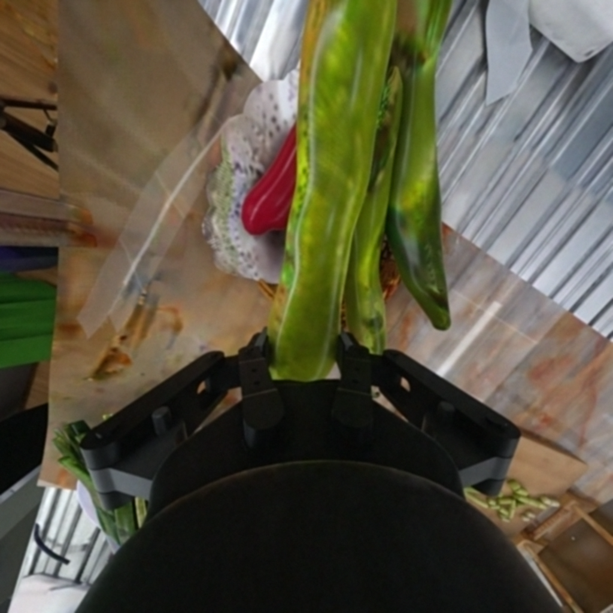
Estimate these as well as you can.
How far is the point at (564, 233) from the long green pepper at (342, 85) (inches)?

approx 12.8 in

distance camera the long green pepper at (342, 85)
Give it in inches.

Its depth is about 3.6 in.

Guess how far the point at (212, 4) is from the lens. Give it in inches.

About 6.8 in from the camera.

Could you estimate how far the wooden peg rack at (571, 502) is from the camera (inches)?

It's roughly 13.0 in from the lens.

